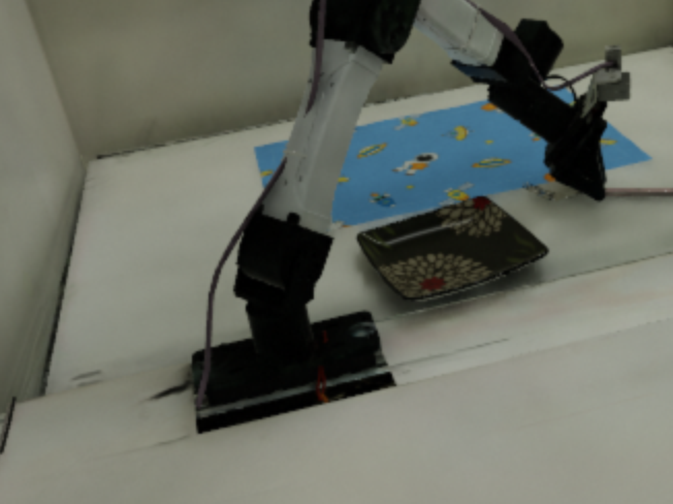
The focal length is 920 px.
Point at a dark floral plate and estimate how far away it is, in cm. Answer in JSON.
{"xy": [496, 240], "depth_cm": 116.8}
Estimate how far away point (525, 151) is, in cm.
142.0
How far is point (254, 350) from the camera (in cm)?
98.0
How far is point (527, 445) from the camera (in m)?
0.845
